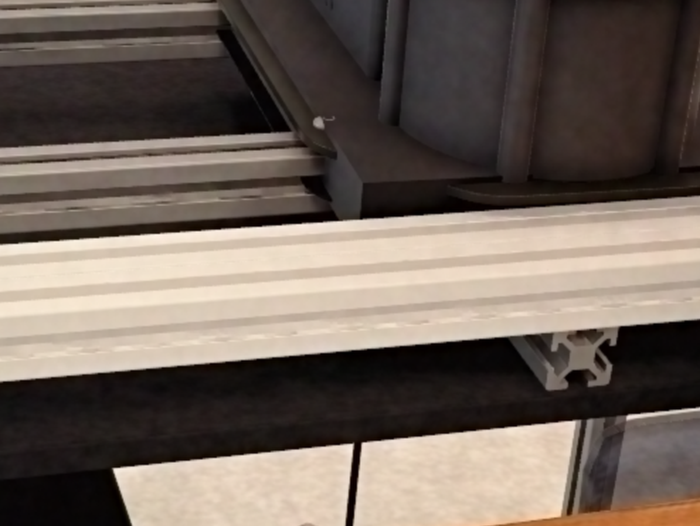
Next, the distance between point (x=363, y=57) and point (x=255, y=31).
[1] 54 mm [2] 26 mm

1

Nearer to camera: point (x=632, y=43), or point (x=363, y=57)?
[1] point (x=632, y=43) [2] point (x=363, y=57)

1

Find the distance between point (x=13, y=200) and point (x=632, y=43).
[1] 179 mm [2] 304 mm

1

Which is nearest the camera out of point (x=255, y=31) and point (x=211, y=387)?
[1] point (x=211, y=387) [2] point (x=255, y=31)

1

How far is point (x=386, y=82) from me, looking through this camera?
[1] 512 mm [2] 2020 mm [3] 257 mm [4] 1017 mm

1

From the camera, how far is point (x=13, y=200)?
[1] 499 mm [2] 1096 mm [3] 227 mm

1

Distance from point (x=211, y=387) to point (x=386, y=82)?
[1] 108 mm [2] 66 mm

1

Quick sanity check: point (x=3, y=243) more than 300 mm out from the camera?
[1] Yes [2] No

1

